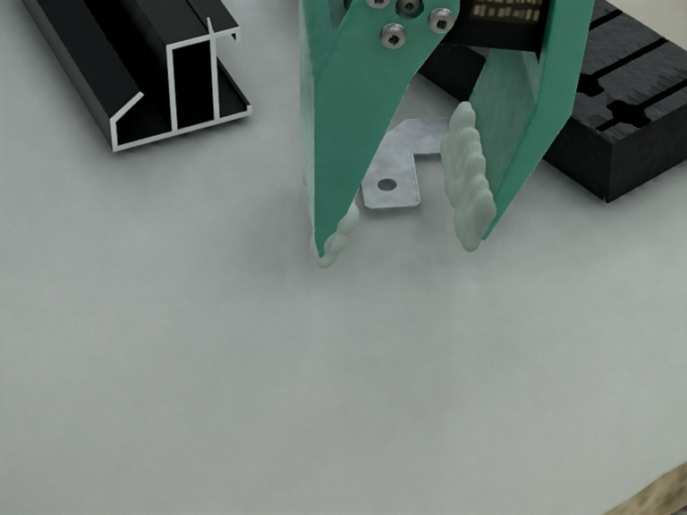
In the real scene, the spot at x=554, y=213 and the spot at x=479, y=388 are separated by 6 cm, point to point.
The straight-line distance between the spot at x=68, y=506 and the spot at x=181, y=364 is 5 cm.
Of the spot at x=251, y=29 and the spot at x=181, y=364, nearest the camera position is the spot at x=181, y=364.
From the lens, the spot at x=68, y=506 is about 48 cm away.
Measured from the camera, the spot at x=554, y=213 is 55 cm away.
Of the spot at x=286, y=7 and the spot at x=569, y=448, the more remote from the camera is the spot at x=286, y=7.
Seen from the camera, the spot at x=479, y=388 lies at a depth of 50 cm.
